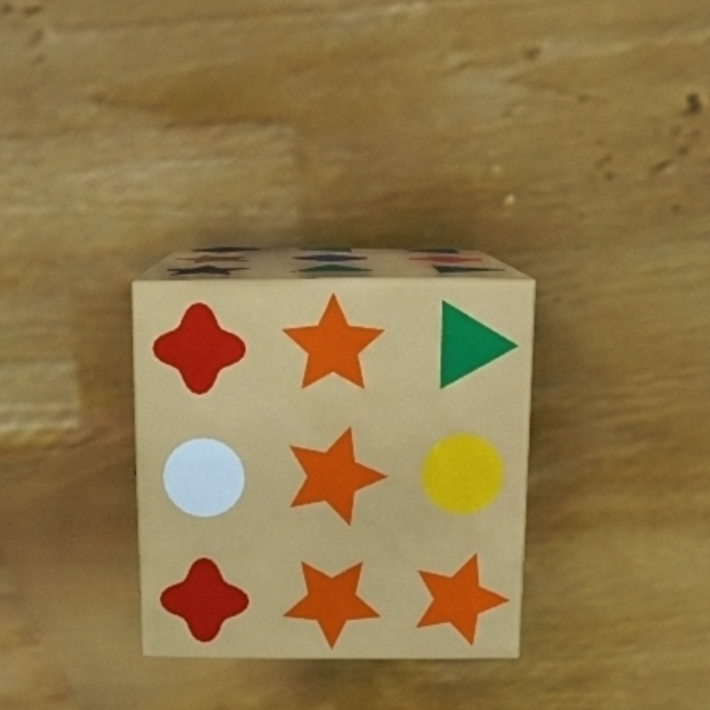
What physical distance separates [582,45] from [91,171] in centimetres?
9.1

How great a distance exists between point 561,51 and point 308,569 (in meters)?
0.11

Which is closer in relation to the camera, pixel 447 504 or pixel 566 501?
pixel 447 504

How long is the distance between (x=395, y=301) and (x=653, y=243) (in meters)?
0.08

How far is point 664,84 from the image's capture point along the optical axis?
0.736 ft

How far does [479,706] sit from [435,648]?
69mm

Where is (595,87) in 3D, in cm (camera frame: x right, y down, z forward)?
(4.3, -4.8, 22.4)

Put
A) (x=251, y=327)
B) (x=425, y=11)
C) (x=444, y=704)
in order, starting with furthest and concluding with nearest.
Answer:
(x=444, y=704) > (x=425, y=11) > (x=251, y=327)

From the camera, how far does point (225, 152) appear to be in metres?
0.22

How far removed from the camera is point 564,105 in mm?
224

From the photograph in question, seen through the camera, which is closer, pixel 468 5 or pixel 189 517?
pixel 189 517

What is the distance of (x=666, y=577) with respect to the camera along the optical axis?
0.24 m

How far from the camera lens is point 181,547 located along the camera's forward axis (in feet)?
0.58

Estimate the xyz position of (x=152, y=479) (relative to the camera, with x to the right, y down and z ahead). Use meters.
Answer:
(-0.029, 0.018, 0.174)

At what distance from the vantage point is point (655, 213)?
8.97 inches

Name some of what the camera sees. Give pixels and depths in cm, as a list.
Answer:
- multicolour puzzle cube (260, 498): 17.5 cm

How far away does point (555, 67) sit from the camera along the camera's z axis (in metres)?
0.22

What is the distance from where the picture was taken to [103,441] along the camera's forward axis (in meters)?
0.23
